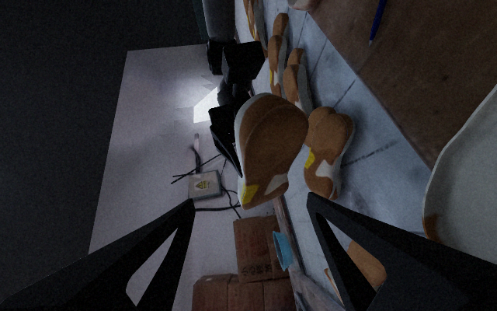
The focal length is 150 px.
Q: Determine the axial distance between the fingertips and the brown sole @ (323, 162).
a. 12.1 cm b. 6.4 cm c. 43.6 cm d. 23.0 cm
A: d
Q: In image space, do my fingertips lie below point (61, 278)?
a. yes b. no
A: b
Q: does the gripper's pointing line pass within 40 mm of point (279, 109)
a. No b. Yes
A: a
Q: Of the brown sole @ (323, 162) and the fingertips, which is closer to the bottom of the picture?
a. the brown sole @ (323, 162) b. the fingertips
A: b
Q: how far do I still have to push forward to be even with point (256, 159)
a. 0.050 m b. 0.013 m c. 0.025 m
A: a
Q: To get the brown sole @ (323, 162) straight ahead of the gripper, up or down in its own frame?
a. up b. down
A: b
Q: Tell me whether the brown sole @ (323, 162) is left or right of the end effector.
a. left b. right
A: b
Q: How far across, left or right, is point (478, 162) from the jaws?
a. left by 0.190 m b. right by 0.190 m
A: b
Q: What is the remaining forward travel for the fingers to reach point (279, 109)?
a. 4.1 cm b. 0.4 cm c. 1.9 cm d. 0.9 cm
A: a
